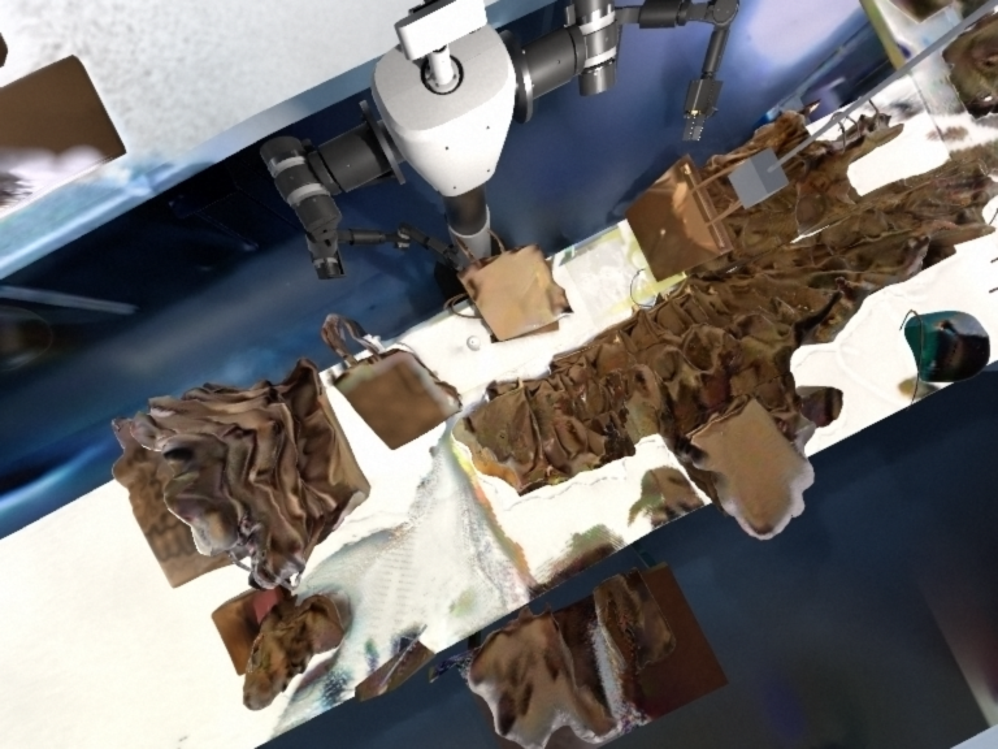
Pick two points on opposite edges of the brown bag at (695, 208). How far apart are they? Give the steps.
Physical span ≈ 36.6 cm
Edges: (674, 163), (718, 256)
Span in pixels = sqrt((718 - 674)^2 + (256 - 163)^2) = 103 px
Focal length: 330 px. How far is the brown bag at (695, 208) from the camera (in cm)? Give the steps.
Depth = focal length * physical span / span in pixels = 330 * 36.6 / 103 = 117.3 cm
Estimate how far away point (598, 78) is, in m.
0.83
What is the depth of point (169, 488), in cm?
81.3
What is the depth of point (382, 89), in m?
0.70
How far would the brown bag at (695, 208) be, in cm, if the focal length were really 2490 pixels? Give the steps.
Depth = focal length * physical span / span in pixels = 2490 * 36.6 / 103 = 884.8 cm
